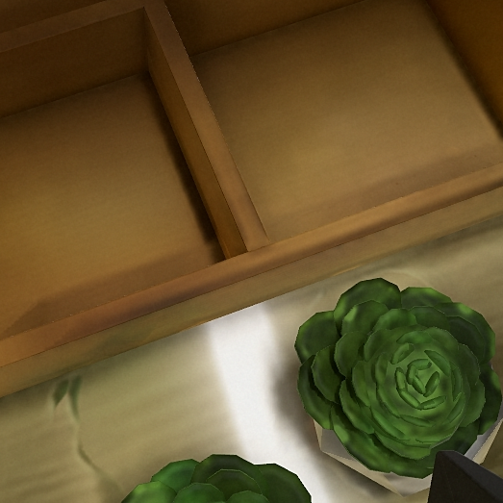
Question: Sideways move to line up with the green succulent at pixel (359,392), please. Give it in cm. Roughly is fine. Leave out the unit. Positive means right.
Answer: 6

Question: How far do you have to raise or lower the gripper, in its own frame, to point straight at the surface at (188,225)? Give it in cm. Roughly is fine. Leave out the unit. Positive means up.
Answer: -2

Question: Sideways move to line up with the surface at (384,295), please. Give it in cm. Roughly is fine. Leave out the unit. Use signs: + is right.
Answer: 7

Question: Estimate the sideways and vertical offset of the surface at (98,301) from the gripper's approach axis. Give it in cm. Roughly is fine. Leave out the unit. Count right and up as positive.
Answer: (-3, -5)

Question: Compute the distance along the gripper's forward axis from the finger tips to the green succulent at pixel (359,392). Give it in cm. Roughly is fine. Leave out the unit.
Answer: 8

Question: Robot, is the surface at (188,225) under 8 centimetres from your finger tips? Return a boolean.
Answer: false

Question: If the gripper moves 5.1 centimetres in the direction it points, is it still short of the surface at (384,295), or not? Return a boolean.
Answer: true

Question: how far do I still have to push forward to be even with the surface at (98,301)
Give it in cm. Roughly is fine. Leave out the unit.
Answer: 15

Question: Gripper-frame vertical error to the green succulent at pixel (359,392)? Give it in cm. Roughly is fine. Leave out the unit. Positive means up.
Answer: -4

